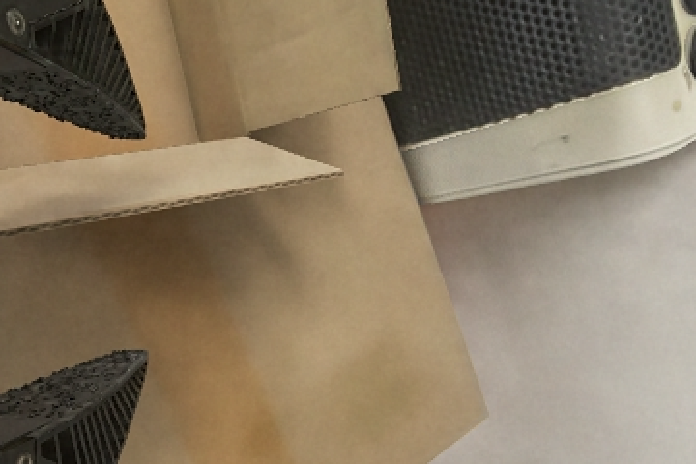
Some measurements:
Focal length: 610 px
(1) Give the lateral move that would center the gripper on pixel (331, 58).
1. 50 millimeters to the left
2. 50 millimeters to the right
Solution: 2
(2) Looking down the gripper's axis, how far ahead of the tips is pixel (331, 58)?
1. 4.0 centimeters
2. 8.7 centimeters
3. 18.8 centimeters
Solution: 2
